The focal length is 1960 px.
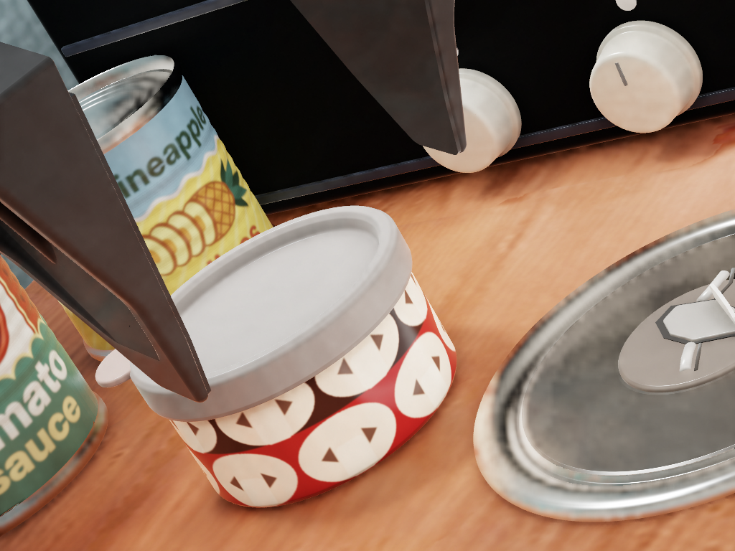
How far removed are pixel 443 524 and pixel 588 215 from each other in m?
0.112

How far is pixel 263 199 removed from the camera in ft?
1.841

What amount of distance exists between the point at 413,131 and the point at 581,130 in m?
0.107

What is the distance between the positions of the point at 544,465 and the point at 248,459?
6.8cm

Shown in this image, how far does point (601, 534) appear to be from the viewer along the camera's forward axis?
1.155 ft

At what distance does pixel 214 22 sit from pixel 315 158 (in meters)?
0.047

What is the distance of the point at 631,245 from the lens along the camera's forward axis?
1.452 feet

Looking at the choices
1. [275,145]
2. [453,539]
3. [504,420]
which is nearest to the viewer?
[453,539]

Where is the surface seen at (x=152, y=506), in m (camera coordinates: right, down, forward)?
(-0.049, 0.053, 0.449)

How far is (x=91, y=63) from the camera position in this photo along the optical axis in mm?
562

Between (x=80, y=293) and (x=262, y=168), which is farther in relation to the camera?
(x=262, y=168)

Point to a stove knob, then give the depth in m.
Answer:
(659, 87), 0.459 m

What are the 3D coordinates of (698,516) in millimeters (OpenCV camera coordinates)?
(58, 42, 342)

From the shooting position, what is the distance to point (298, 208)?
56.4 cm

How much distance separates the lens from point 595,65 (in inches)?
18.30

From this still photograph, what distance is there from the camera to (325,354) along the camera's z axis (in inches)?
15.77

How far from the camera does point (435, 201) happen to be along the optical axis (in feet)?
1.703

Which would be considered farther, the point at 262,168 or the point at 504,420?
the point at 262,168
